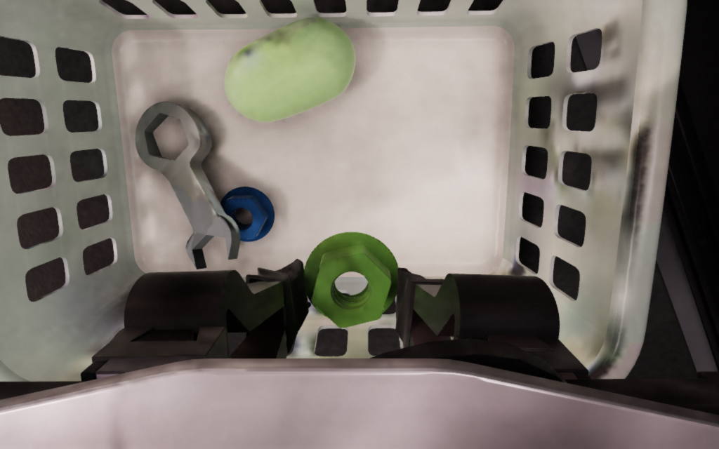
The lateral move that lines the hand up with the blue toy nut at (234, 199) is three inches to the left.
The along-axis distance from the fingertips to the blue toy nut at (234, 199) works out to four inches.
